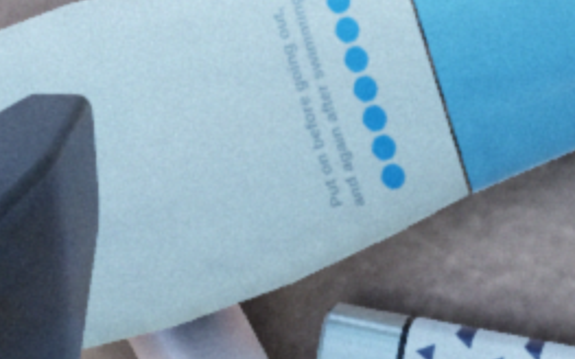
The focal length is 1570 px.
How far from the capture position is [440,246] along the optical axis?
279 mm

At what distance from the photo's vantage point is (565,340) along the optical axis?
0.28 m

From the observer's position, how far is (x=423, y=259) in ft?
0.92

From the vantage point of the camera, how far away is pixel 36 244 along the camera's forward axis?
0.303 feet

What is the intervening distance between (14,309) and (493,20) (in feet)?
0.54

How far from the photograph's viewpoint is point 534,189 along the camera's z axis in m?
0.27

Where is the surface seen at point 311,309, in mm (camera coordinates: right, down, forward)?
(4, 24, 288)

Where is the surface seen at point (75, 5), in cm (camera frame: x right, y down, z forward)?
(-3.4, -2.8, 25.6)

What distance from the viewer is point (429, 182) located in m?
0.25

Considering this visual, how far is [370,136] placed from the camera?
9.65 inches

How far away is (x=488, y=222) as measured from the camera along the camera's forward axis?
0.28 m

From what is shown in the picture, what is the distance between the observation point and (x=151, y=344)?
0.903 ft

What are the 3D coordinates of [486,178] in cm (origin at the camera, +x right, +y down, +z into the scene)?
(3.2, 0.0, 25.1)
